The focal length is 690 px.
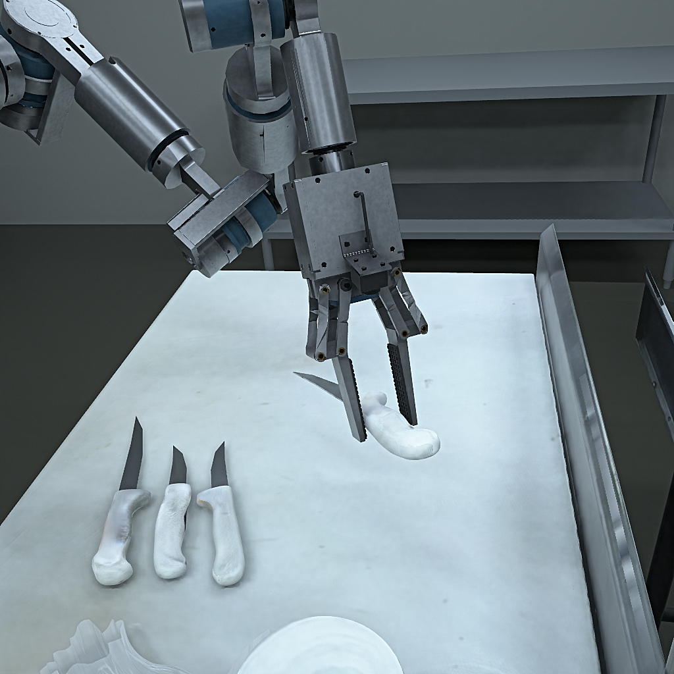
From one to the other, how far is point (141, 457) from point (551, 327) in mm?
611

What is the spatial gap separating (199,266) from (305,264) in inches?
10.20

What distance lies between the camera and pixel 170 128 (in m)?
0.789

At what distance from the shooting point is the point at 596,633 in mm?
645

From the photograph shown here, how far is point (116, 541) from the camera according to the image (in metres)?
0.727

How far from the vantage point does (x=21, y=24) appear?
0.788 m

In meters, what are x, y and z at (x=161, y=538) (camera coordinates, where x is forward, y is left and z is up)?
(0.726, 0.186, -0.213)

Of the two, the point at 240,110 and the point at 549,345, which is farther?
the point at 549,345

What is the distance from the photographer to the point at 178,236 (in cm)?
75.2

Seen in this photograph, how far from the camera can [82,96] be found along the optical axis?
0.795 metres

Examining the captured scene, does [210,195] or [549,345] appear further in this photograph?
[549,345]

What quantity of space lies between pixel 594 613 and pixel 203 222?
0.567 m

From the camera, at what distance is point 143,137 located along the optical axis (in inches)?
30.86

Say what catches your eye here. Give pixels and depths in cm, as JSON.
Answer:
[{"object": "large knife", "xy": [378, 416], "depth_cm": 58.0}]

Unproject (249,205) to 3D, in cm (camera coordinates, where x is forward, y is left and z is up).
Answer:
(78.7, 10.1, 15.1)

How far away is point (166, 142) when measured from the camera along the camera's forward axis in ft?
2.596

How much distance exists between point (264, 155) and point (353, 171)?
169 mm

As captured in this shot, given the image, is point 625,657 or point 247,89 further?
point 247,89
